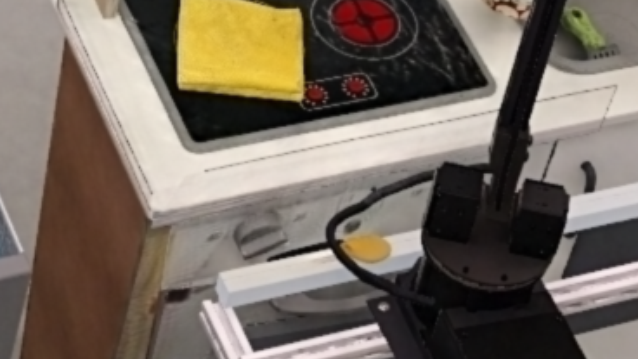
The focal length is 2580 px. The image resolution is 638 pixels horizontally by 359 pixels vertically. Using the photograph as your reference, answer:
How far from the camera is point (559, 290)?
1968 millimetres

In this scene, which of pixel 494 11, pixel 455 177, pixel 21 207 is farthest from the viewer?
pixel 21 207

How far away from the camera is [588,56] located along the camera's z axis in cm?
227.0

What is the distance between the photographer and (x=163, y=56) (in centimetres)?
210.8

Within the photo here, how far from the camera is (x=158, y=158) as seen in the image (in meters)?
2.040

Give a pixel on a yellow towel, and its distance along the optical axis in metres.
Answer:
(266, 52), 2.113 metres

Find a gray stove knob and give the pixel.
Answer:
(267, 229)

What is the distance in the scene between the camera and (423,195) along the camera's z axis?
214.9 cm

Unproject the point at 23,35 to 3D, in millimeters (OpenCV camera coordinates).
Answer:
(-346, -169, 3044)

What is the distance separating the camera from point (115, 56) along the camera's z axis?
82.85 inches

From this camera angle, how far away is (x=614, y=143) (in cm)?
220.4

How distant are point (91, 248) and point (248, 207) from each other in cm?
28.0

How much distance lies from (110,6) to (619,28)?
48.9cm

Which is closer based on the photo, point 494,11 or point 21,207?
point 494,11

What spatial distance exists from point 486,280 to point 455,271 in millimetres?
23

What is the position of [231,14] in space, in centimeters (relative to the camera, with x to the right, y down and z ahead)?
(-7.2, -13.6, 213.5)

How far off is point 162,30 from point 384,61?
185mm

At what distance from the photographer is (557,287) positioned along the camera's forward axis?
77.31 inches
